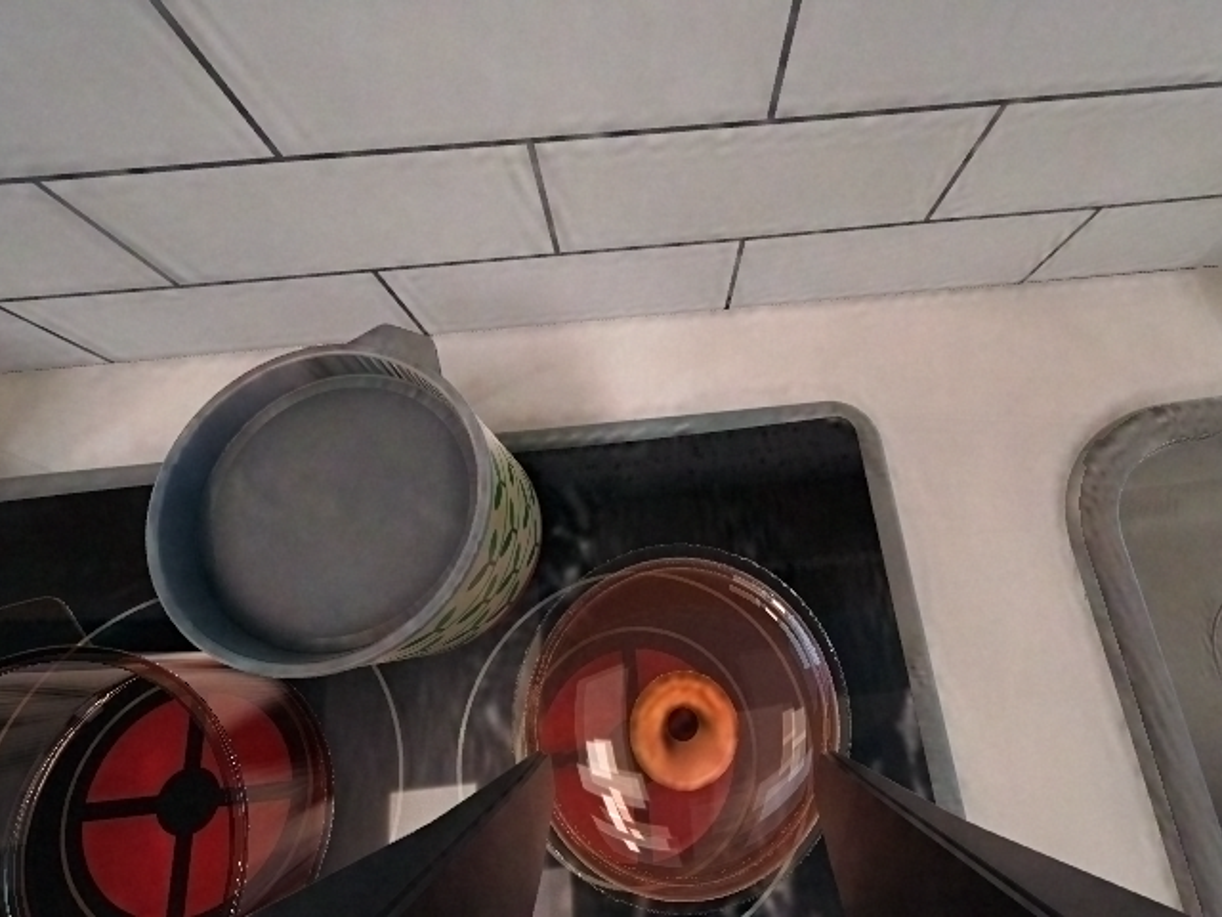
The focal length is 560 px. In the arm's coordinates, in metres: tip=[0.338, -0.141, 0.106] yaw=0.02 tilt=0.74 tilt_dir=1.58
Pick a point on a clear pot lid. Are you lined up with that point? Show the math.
Clear pot lid: at (716, 784)
Where the gripper would land if lowered straight down: (678, 737)
Gap right in the image ≈ 0.009 m
Gap up in the image ≈ -0.010 m
Image right, in the arm's axes = (cos(yaw), sin(yaw)) = (cos(0.02), sin(0.02)) = (1.000, 0.020)
Image up, in the arm's axes = (-sin(yaw), cos(yaw)) = (-0.020, 1.000)
Move = gap right × image right + gap up × image up = 0.009 × (1.000, 0.020) + (-0.010) × (-0.020, 1.000) = (0.009, -0.010) m
Target = tip + move = (0.338, -0.141) + (0.009, -0.010) = (0.347, -0.151) m
Length of the move = √(0.009² + (-0.010)²) = 0.013 m
Lined up (within 0.02 m)? 0.013 < 0.02, so yes
